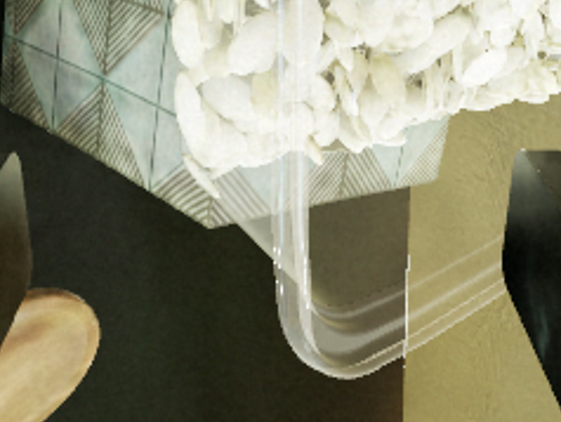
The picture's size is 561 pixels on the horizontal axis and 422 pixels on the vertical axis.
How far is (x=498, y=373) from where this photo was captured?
0.557m

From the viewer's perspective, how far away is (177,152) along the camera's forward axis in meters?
0.251

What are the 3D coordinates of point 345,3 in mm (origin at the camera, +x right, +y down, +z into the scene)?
(17, -53, 217)

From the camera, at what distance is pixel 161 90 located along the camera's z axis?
25.2 cm

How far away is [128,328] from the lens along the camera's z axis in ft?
1.385

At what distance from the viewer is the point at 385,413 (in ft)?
2.069

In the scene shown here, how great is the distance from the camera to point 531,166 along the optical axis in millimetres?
116

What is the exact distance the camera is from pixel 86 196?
0.374 m

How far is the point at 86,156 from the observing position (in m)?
0.366

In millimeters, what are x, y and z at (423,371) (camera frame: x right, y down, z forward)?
(99, 110, 612)

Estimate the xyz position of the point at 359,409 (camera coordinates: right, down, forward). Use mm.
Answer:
(53, 133, 603)

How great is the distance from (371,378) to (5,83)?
36.2cm

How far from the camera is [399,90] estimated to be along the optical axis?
23.8 cm
